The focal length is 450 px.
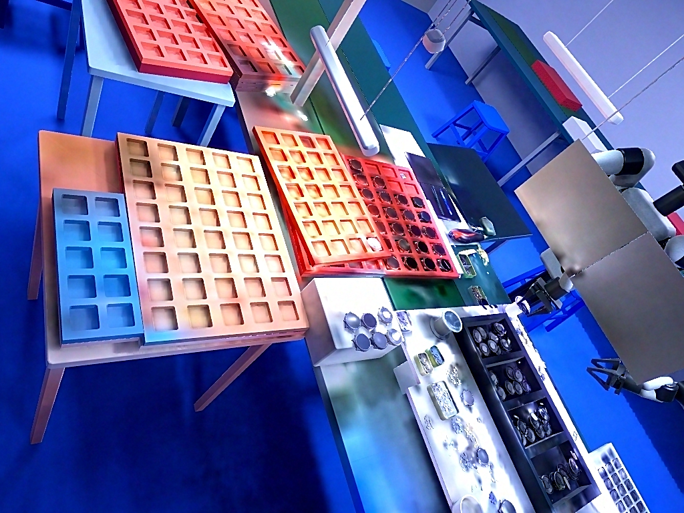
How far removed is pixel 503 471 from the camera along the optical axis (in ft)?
3.62

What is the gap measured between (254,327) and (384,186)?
0.81 m

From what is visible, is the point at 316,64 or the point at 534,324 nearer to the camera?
the point at 316,64

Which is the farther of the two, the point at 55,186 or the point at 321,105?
the point at 321,105

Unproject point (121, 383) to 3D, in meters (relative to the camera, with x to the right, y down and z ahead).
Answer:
(-0.740, 0.426, 1.514)

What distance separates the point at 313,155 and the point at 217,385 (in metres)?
0.80

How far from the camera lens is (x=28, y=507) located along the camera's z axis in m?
1.22

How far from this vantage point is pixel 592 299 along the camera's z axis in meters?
1.16

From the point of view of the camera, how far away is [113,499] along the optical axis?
132.9cm

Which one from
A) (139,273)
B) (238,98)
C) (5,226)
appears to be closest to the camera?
(139,273)

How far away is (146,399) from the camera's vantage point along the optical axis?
1.53 meters

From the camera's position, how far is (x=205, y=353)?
172.7 centimetres

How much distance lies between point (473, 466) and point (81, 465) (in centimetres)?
112.4

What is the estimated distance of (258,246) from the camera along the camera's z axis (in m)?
1.13

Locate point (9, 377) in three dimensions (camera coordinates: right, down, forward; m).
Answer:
(-1.002, 0.364, 1.357)

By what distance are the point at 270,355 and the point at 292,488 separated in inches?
19.95

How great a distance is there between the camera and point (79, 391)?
4.702 feet
